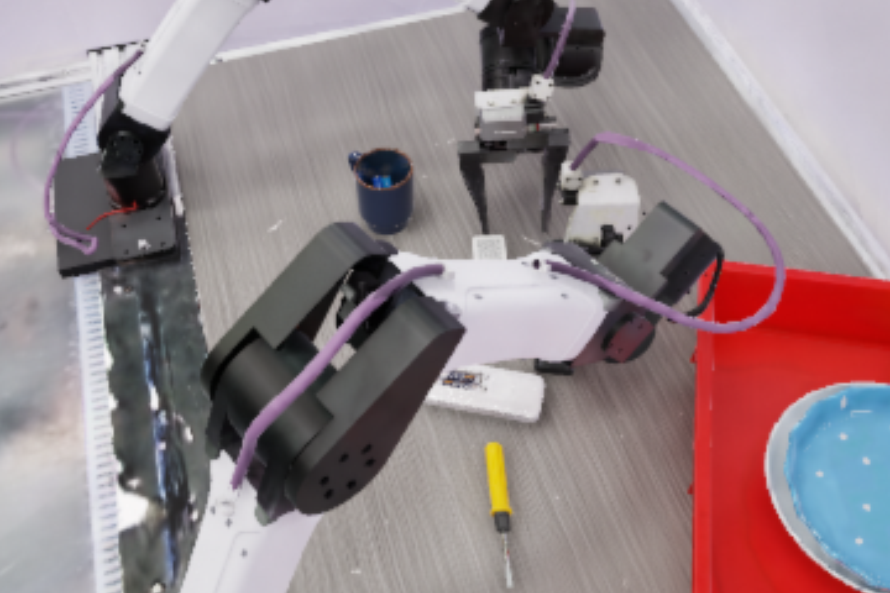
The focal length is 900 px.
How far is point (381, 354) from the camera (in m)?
0.433
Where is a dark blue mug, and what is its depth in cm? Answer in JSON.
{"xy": [394, 208], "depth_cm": 98.1}
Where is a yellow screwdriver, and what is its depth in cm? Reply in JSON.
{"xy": [495, 473], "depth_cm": 83.0}
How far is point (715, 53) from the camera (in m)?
1.203
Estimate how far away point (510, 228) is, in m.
1.022
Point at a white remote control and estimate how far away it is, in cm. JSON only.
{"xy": [527, 396], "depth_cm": 87.0}
